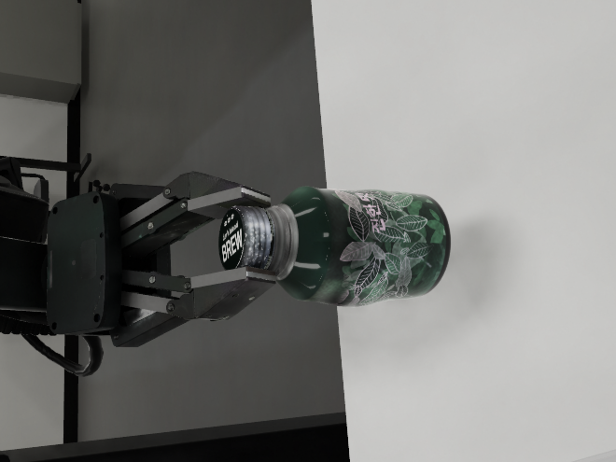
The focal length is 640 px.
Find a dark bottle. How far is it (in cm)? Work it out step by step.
Location: (396, 256)
Endpoints: (351, 306), (356, 189)
Apparent size = √((356 − 351)² + (306 − 189)²) = 117 px
Real size ≈ 6.9 cm
Depth = focal length × real size / apparent size = 640 × 6.9 / 117 = 37.7 cm
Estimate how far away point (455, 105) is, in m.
0.487
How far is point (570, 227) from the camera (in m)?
0.393
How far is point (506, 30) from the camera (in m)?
0.446
